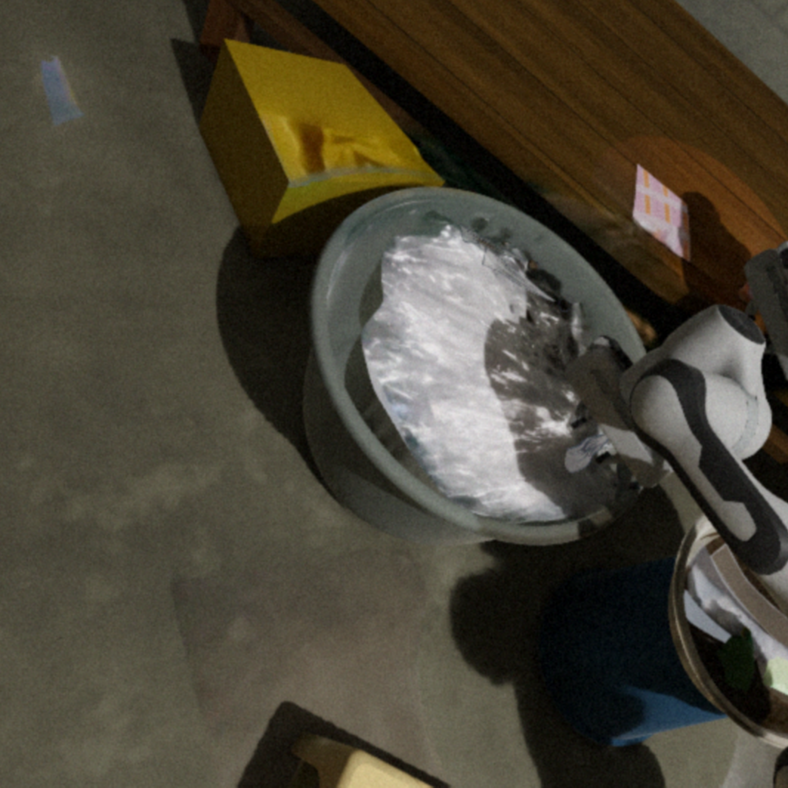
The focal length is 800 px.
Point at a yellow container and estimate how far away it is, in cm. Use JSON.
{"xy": [331, 144], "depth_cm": 125.7}
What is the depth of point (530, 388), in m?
1.20
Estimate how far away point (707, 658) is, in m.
1.00
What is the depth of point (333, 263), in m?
1.08
